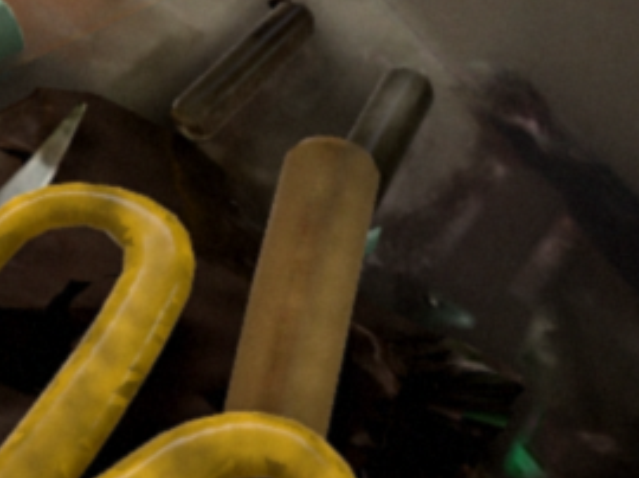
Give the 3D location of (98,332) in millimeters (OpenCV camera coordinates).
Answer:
(-40, 17, 249)

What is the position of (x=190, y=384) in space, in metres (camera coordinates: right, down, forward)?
(-0.025, 0.028, 0.266)

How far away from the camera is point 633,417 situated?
1.080ft

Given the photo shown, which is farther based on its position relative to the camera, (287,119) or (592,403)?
(287,119)

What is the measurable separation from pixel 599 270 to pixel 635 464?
0.054 metres

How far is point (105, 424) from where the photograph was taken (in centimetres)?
24.3

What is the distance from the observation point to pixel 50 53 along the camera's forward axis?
0.371 metres

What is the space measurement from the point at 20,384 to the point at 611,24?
0.199 meters

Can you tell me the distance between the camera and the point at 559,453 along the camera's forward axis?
0.322 m

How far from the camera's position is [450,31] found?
390 millimetres

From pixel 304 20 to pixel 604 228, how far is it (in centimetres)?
9.8

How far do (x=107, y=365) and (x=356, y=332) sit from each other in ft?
0.209

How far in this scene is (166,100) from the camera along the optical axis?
1.203 ft

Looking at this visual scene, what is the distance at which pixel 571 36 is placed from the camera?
15.52 inches

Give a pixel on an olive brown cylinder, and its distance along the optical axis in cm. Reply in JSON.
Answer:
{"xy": [280, 39], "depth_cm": 36.5}

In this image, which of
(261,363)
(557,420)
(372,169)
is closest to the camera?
(261,363)

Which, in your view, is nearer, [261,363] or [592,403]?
[261,363]

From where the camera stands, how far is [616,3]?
0.403 meters
